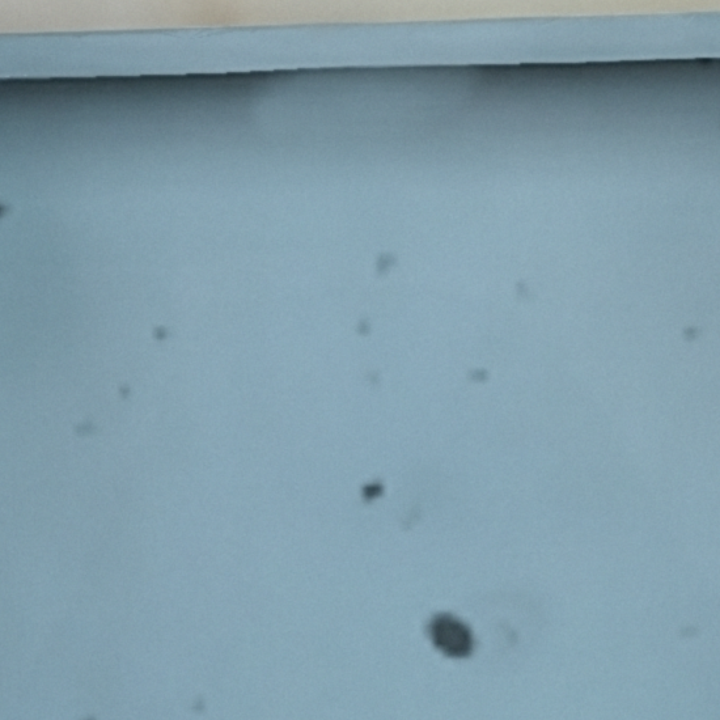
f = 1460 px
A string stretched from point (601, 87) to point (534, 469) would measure 2.3 cm.
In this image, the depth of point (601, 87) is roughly 8.5 cm.
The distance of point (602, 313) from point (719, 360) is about 0.8 cm.
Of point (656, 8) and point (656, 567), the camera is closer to point (656, 567).
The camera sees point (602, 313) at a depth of 8.7 cm.
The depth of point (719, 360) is 8.7 cm.
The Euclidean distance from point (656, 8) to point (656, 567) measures 5.8 cm.
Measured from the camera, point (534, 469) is 8.9 cm away.
